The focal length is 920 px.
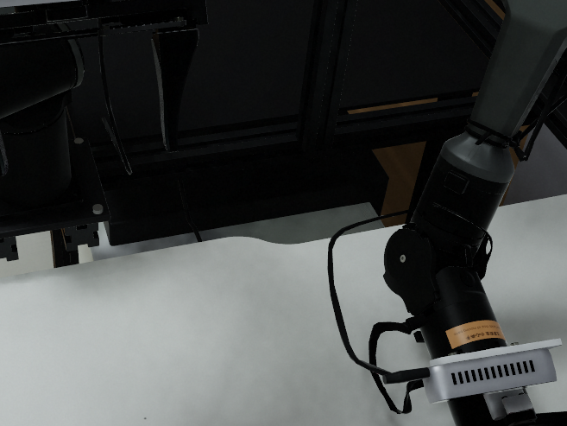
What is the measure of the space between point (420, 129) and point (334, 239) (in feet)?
1.069

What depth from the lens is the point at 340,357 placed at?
781mm

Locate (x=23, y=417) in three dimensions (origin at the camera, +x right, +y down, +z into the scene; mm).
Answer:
(-201, 158, 706)

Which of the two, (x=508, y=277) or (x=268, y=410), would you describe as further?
(x=508, y=277)

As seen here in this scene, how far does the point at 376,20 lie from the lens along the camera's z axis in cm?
113.8

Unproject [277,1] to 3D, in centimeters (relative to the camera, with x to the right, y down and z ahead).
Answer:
(-0.8, -26.4, 114.9)

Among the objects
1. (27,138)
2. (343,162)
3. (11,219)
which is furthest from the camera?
(343,162)

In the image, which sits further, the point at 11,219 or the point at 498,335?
the point at 11,219

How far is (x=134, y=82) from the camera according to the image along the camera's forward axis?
3.278ft

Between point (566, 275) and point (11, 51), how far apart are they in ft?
1.766

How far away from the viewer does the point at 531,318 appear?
83.5 centimetres

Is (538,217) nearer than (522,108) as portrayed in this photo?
No

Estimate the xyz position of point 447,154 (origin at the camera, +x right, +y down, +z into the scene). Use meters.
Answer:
(0.124, -0.044, 0.704)

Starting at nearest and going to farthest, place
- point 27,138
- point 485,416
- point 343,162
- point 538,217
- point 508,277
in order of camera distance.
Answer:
point 485,416 < point 27,138 < point 508,277 < point 538,217 < point 343,162

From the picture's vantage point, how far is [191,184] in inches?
48.97

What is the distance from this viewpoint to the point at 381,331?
2.374ft

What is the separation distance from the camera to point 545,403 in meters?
0.769

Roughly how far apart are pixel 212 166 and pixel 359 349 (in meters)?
0.268

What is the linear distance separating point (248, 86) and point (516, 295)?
36.6cm

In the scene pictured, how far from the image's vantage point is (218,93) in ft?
3.278

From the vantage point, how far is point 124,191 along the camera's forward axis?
1221 mm

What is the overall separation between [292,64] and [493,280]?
351mm

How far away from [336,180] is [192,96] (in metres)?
0.344
